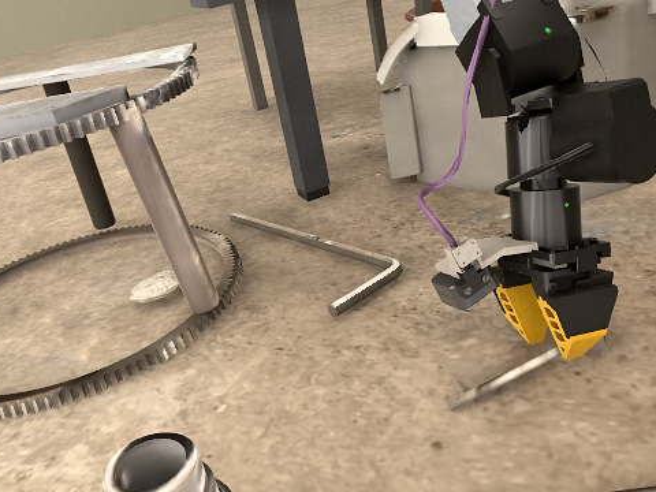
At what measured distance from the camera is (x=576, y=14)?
0.794 meters

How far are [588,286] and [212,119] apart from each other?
121.0cm

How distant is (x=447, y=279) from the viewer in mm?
561

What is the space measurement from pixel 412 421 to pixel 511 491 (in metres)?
0.106

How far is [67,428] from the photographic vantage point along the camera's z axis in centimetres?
64.1

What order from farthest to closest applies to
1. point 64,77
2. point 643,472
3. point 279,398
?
point 64,77 → point 279,398 → point 643,472

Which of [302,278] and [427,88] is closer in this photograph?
[302,278]

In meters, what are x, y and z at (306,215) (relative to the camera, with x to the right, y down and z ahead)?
(-0.031, -0.045, 0.992)

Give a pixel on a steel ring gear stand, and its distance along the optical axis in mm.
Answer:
[48, 123], 599 mm

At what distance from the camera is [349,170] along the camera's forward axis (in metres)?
1.130

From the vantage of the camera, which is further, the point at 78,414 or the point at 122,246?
the point at 122,246

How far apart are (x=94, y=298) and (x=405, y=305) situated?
408 millimetres

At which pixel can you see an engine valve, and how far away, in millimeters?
(503, 377), 574 millimeters

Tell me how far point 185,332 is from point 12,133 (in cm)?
26.2

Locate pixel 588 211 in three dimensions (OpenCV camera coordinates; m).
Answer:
(0.322, -0.043, 0.844)

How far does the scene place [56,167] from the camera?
4.836 ft

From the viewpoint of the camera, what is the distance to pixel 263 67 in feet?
6.790

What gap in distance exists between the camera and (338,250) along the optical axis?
848 millimetres

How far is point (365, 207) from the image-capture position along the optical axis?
980 millimetres
